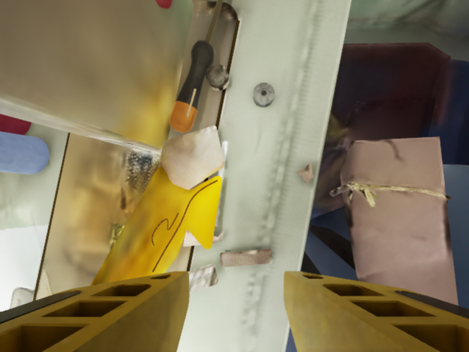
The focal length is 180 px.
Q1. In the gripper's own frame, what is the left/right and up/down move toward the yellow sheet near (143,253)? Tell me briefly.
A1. Move 8.5 centimeters to the left and 3.2 centimeters down.

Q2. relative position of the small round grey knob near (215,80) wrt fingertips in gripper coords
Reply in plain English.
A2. Roughly 2.0 centimeters to the left, 13.5 centimeters up and 11.4 centimeters forward.

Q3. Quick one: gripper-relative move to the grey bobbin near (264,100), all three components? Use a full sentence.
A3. That's 2.9 centimeters to the right, 11.4 centimeters up and 11.3 centimeters forward.

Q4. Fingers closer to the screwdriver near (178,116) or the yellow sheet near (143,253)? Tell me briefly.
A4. closer: the yellow sheet

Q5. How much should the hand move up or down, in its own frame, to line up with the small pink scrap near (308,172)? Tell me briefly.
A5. It's 4.2 centimeters up.

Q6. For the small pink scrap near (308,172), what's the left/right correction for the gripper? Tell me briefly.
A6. Best guess: 7.2 centimeters to the right.

